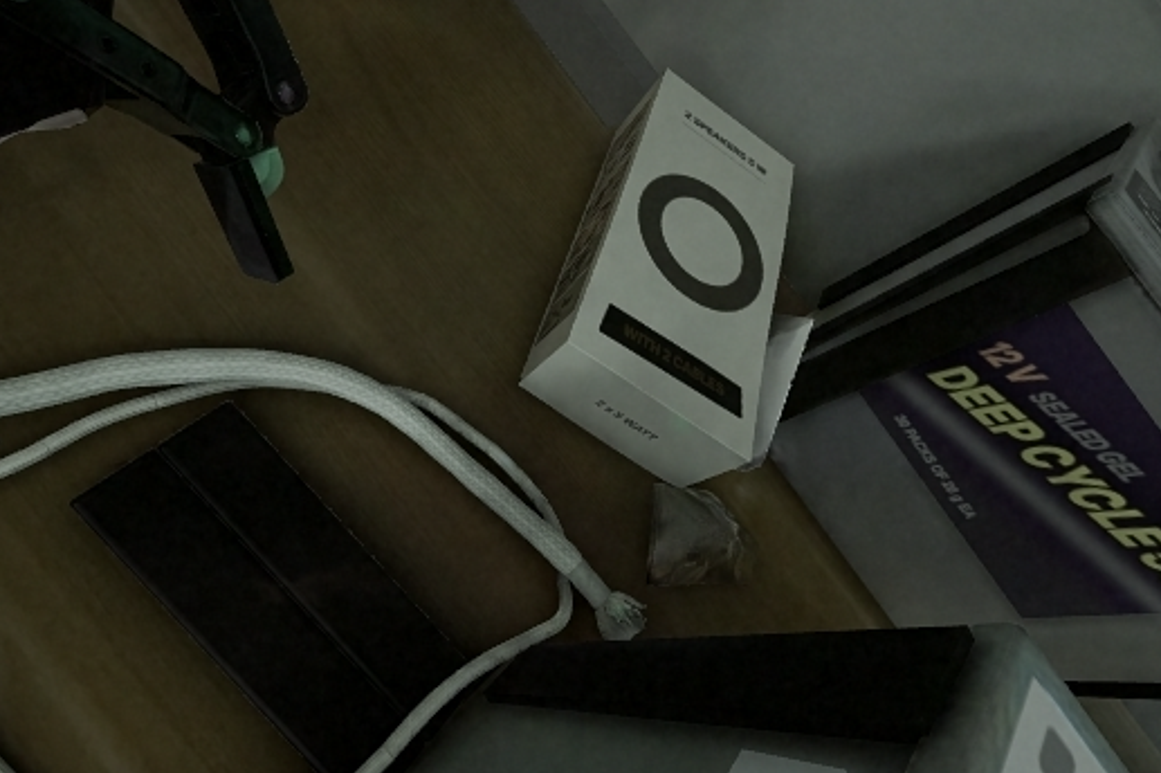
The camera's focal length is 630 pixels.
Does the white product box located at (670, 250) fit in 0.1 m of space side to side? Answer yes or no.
No.

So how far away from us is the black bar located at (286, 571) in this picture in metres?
0.241 m.

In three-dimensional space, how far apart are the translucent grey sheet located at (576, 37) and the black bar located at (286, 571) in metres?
0.425 m.

